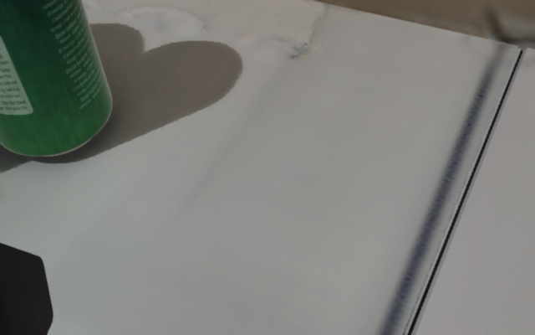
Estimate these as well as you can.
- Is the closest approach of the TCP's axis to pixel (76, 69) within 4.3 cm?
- No
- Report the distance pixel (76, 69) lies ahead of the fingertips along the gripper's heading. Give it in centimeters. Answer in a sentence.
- Along the tool axis, pixel (76, 69) sits beyond the tool tip by 22.3 cm.
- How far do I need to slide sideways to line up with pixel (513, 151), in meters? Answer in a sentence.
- The lateral move that lines the hand up with pixel (513, 151) is 0.125 m right.
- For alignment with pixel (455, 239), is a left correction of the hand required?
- No
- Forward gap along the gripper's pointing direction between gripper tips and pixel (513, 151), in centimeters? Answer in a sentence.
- Measured along the approach axis, the fingertips are short of pixel (513, 151) by 22.3 cm.
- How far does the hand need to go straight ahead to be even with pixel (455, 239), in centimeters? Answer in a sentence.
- Along where the gripper points, the separation between its tips and pixel (455, 239) is 17.3 cm.
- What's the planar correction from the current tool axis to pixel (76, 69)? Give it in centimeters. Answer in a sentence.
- To line the gripper up with pixel (76, 69) in its own frame, it should move 9.9 cm left and 4.1 cm down.
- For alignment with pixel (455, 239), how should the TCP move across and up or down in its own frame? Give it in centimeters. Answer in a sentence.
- To center pixel (455, 239) on the tool axis, the gripper moves 8.3 cm right and 10.7 cm down.
